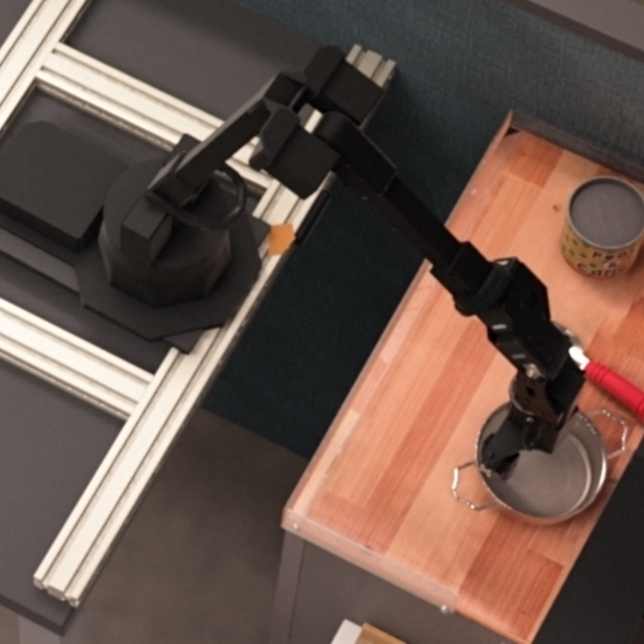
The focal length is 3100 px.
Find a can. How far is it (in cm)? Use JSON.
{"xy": [603, 205], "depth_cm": 258.7}
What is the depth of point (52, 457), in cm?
252.1
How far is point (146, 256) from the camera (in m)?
2.49
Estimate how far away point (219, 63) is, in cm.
271.0
